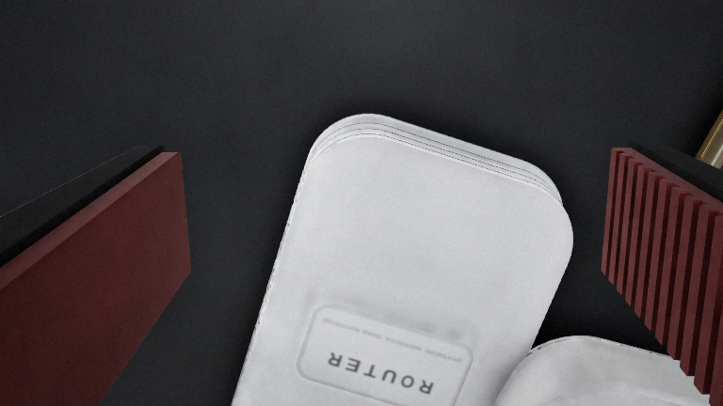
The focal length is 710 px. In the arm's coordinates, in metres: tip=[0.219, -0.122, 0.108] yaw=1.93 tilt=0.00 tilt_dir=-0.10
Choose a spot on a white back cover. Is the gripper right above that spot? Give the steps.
White back cover: at (359, 267)
Going straight down, the gripper lands at: (390, 160)
Gap right in the picture ≈ -0.008 m
Gap up in the picture ≈ -0.025 m
Picture right, in the arm's axes = (cos(yaw), sin(yaw)) = (cos(1.93), sin(1.93)) = (-0.352, 0.936)
Picture up, in the arm's axes = (-sin(yaw), cos(yaw)) = (-0.936, -0.352)
Move = gap right × picture right + gap up × picture up = -0.008 × (-0.352, 0.936) + (-0.025) × (-0.936, -0.352) = (0.026, 0.001) m
Target = tip + move = (0.219, -0.122) + (0.026, 0.001) = (0.245, -0.121) m
Length of the move = √(0.026² + 0.001²) = 0.026 m
Lined up (within 0.02 m)? 0.026 ≥ 0.02, so no
